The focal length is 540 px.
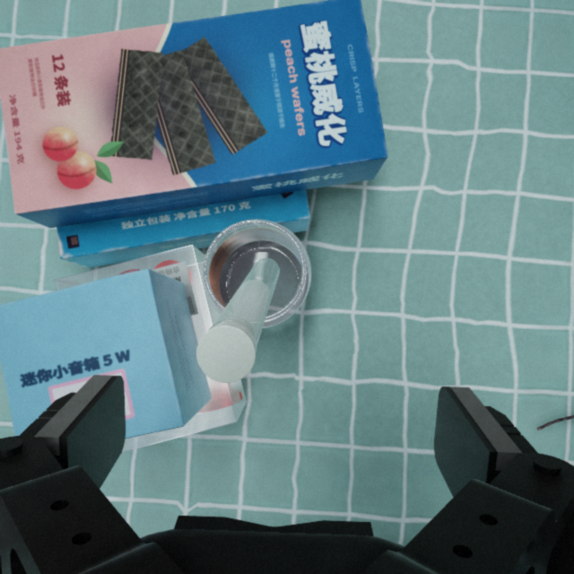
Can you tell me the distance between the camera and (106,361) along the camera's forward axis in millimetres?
229

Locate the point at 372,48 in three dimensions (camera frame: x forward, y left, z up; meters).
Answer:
(0.410, -0.065, 0.180)

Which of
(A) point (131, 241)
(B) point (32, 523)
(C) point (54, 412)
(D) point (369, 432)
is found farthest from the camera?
(D) point (369, 432)

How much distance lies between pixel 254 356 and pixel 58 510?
11.3 cm

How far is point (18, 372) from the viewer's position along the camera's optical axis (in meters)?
0.229

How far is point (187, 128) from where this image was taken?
0.993 ft

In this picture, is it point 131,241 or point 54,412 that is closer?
point 54,412

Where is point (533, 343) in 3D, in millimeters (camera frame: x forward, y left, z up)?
(397, -181, -42)

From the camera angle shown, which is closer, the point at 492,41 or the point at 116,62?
the point at 116,62

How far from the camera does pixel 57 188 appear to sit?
0.300 m

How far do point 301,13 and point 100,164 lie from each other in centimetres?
14.3

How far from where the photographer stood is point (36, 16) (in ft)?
1.342

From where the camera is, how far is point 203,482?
38.9 cm

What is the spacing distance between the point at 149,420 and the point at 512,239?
30.0 centimetres

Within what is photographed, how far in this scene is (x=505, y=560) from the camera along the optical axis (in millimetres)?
69

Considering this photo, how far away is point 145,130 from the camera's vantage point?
30.2 centimetres

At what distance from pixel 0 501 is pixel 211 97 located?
0.864 feet
